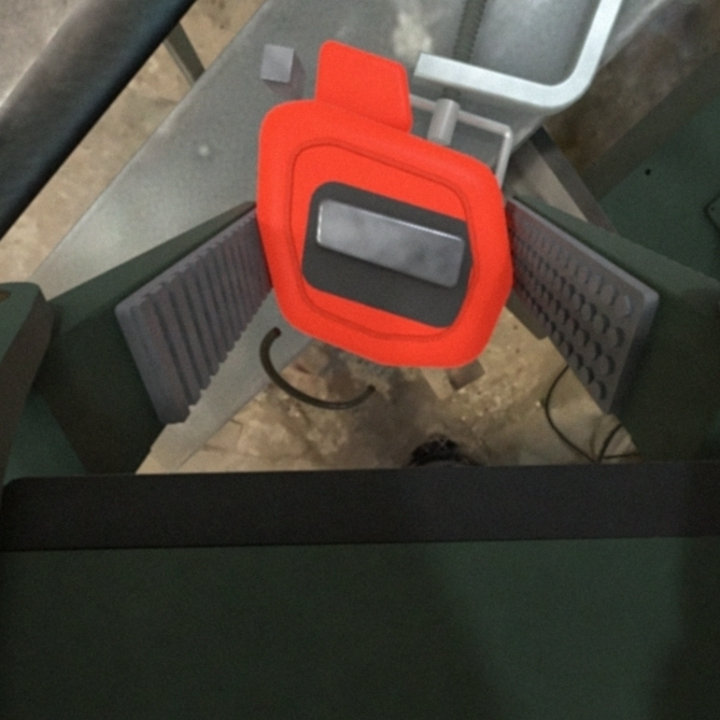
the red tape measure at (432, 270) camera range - 3.5 inches
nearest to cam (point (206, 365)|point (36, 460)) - point (36, 460)
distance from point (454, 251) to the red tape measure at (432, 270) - 0.3 inches
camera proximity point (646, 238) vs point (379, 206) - point (379, 206)
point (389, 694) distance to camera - 0.7 inches
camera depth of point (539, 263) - 3.1 inches
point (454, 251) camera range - 3.4 inches
